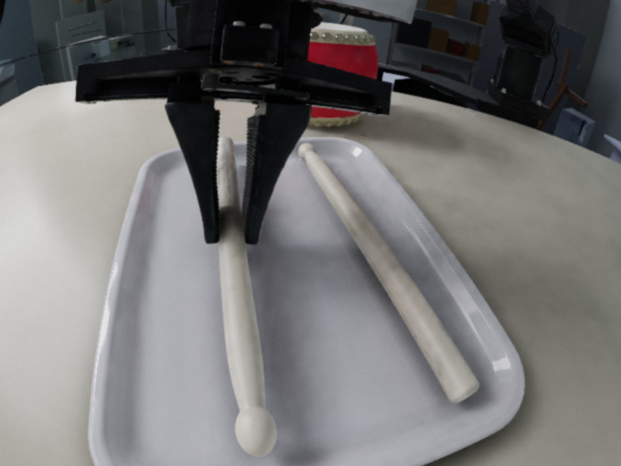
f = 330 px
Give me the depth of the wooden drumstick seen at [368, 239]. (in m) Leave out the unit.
0.183

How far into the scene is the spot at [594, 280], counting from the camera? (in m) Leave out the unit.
0.196

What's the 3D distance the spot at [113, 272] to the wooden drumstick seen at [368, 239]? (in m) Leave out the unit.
0.140

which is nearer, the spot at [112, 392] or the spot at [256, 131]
spot at [112, 392]

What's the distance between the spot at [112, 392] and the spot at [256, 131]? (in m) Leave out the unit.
0.131

